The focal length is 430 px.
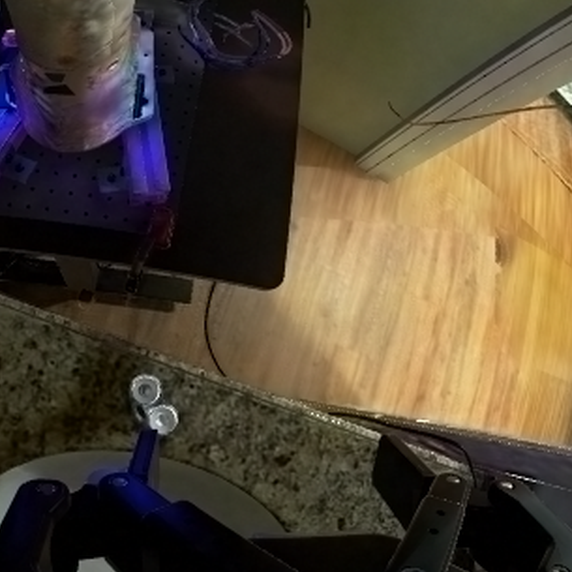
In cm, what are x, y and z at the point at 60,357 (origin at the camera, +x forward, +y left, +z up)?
(36.3, 21.1, -6.2)

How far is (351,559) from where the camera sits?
0.079 m

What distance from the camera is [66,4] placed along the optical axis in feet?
0.824

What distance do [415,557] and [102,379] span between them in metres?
0.366

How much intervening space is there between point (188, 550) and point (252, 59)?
2.225ft

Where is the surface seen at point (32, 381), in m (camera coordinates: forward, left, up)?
(0.348, 0.237, -0.083)

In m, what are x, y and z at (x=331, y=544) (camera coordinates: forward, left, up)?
(0.084, -0.012, -0.057)

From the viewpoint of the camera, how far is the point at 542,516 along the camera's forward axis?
3.73 inches

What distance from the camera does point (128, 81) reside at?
1.327ft

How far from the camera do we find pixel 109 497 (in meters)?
0.089

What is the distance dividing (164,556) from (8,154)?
0.528m

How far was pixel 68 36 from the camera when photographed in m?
0.285

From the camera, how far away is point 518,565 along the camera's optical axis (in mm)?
92

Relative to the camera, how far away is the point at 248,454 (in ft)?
1.376

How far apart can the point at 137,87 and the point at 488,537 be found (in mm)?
480

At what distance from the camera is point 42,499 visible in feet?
0.265
